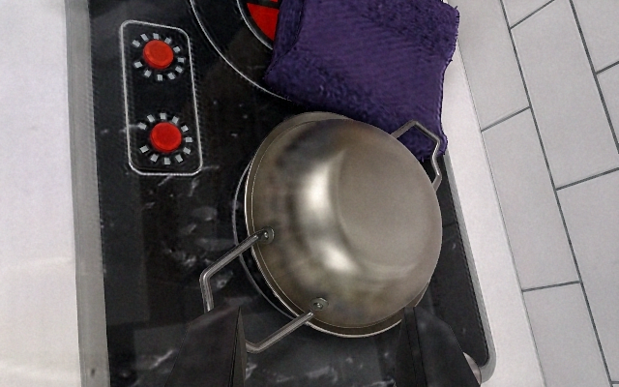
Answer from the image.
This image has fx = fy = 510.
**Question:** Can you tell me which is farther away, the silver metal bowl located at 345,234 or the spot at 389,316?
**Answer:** The spot at 389,316 lies farther out.

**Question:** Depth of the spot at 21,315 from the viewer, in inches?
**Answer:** 6.5 in.

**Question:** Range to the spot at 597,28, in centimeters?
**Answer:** Maybe 25.6 cm.

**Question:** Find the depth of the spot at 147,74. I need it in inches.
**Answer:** The depth is 8.1 in.

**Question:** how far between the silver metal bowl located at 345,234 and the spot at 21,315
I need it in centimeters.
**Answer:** Around 11.0 cm, point to point.

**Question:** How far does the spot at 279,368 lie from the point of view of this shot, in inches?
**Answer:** The spot at 279,368 sits about 7.8 in away.

